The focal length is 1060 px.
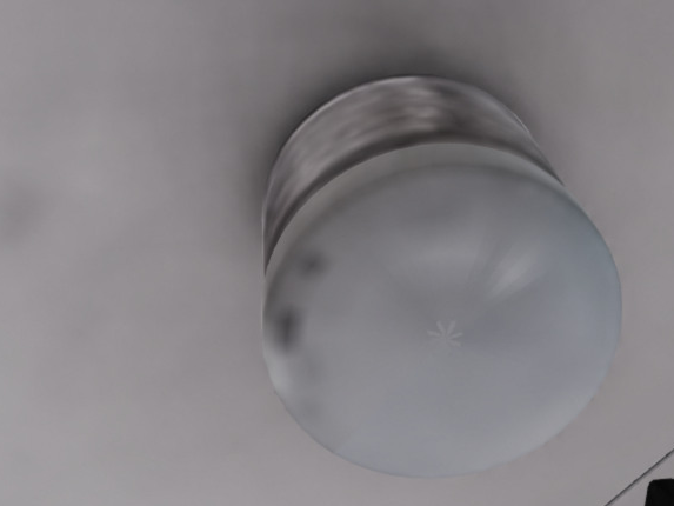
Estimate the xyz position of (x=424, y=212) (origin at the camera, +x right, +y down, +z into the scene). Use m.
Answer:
(0.014, -0.006, 0.166)

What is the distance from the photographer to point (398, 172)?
16.5 centimetres

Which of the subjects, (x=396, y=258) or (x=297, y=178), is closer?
(x=396, y=258)

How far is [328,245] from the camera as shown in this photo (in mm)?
168

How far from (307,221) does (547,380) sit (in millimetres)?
51

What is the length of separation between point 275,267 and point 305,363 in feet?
0.057

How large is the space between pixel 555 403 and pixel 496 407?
0.034 ft

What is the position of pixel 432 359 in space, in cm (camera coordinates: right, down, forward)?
(1.6, 1.8, 17.9)

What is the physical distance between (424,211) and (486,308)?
2.1cm

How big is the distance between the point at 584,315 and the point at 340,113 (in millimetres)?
59

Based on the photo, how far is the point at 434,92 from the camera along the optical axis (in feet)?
0.651

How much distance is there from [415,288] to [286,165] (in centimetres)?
4.3

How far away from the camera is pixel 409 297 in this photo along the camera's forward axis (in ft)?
0.569

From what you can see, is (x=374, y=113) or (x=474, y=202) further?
(x=374, y=113)

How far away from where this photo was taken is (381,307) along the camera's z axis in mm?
174

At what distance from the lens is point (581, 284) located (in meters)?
0.175

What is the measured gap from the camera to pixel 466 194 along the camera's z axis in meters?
0.166

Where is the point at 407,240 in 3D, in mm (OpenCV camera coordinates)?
(11, -2, 168)

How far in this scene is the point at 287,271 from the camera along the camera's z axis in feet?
0.557

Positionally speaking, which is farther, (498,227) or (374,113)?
(374,113)

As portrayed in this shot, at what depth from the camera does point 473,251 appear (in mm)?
170
